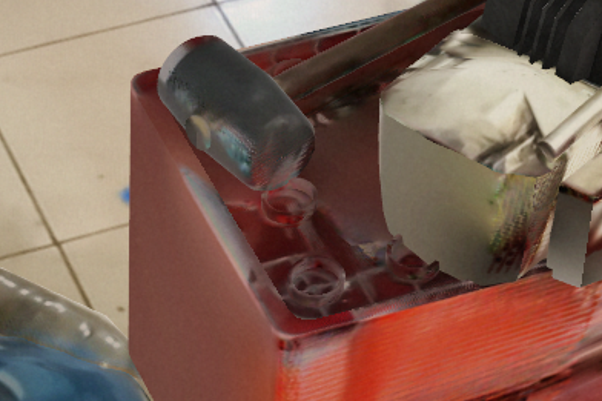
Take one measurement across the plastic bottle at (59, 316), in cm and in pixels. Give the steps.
Real size ≈ 5.5 cm
Edge pixels: (46, 347), (68, 298)
Apparent size = sqrt((68 - 46)^2 + (347 - 298)^2) = 54 px
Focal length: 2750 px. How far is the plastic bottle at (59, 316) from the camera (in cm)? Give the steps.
Depth = focal length * real size / apparent size = 2750 * 5.5 / 54 = 280.1 cm
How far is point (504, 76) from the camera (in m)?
1.680
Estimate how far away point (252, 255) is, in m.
1.734
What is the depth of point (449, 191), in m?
1.676
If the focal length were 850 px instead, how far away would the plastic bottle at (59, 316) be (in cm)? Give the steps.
Depth = focal length * real size / apparent size = 850 * 5.5 / 54 = 86.6 cm
